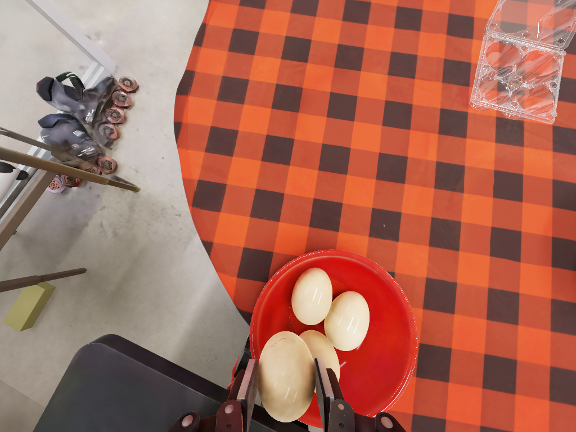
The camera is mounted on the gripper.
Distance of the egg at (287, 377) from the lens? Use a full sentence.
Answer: The camera is separated from the egg at (287, 377) by 11.7 cm.
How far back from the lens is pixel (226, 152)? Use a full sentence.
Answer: Pixel (226, 152) lies at roughly 25.2 cm from the camera.
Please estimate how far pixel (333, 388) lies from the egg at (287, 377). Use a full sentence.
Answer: The direct distance between pixel (333, 388) and the egg at (287, 377) works out to 2.9 cm.
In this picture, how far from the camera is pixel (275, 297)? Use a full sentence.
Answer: In this image, the depth of pixel (275, 297) is roughly 21.1 cm.
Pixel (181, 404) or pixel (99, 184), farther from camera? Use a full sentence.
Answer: Measured from the camera, the farther of pixel (181, 404) and pixel (99, 184) is pixel (99, 184).
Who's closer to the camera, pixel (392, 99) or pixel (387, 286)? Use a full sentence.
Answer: Between pixel (387, 286) and pixel (392, 99), the nearer to the camera turns out to be pixel (387, 286).
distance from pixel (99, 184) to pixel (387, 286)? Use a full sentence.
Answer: The vector from pixel (99, 184) to pixel (387, 286) has a length of 143.3 cm.
